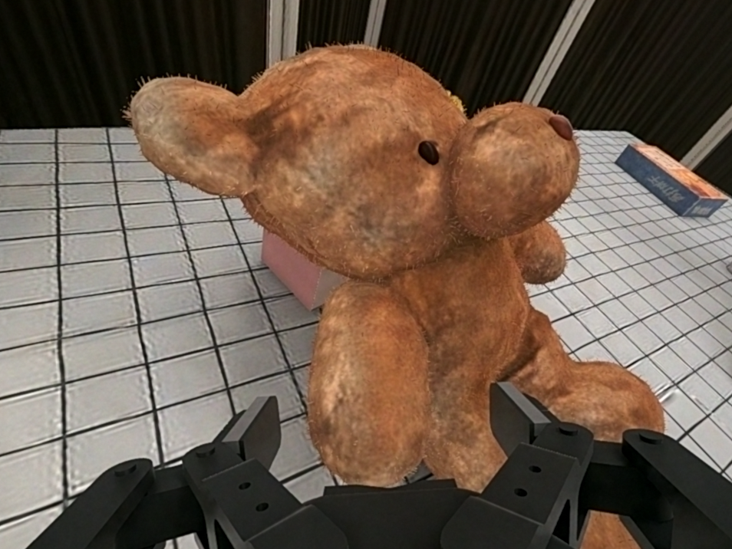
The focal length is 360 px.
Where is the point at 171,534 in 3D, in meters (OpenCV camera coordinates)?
(-0.051, 0.068, 0.089)

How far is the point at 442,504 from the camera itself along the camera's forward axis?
7.1cm

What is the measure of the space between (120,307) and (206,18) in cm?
65.0

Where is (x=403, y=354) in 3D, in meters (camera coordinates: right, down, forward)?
(0.019, 0.041, 0.174)

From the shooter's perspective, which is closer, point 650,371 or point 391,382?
point 391,382

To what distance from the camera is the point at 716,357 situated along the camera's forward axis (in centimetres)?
41.8

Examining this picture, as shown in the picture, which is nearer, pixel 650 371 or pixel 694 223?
pixel 650 371

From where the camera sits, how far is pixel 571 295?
439 millimetres

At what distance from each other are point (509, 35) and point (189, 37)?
2.969ft

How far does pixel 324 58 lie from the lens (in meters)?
0.182

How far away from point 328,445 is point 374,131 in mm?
143

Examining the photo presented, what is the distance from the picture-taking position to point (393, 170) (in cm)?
17.4

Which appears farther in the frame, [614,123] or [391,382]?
[614,123]

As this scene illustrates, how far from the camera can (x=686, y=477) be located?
0.236 feet

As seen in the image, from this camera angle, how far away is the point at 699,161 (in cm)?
124.3

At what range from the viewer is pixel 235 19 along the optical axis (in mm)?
732

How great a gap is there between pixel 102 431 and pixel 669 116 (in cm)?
162.3
